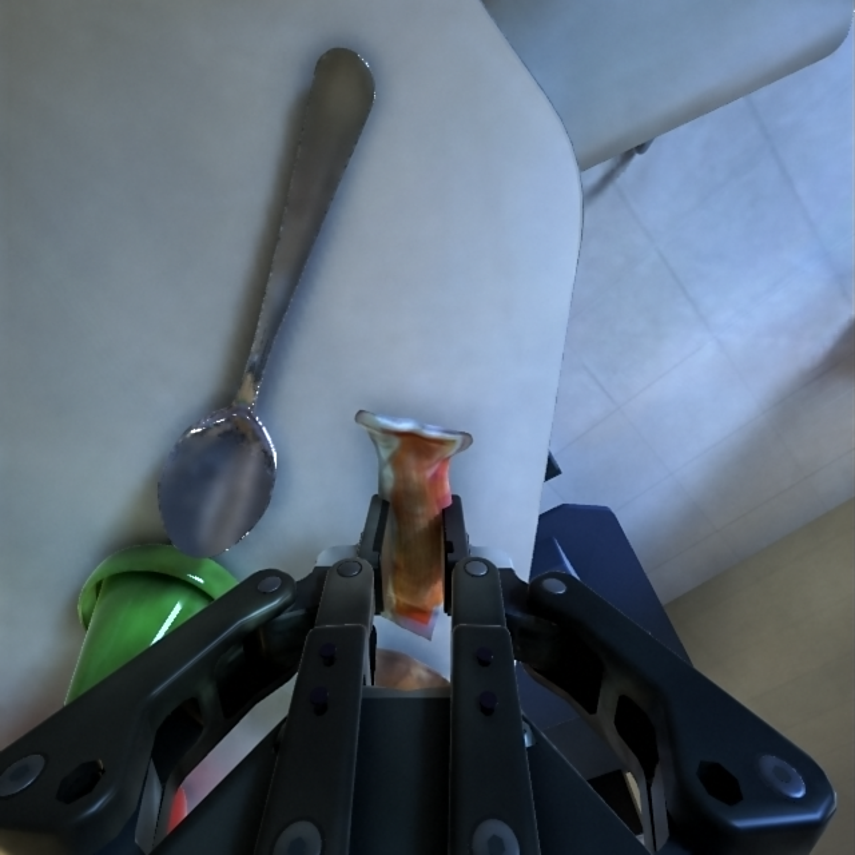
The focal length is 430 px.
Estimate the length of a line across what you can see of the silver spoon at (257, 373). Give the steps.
True size ≈ 16.5 cm
Edges: (189, 555), (372, 73)
Size in the image = √((372 - 189)² + (555 - 73)²) = 516 px
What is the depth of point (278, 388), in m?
0.155
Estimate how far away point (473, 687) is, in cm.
7.5
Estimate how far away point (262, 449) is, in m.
0.162
